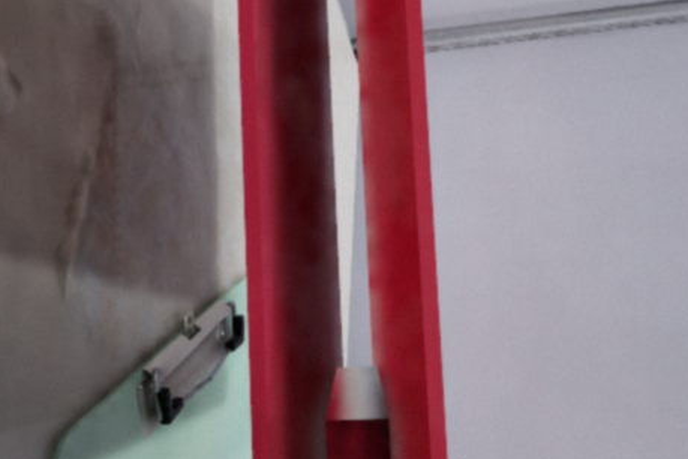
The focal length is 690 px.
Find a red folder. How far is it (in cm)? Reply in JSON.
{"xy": [372, 452], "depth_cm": 16.9}
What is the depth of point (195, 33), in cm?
38.0
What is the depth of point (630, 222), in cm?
70.6
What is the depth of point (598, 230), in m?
0.711
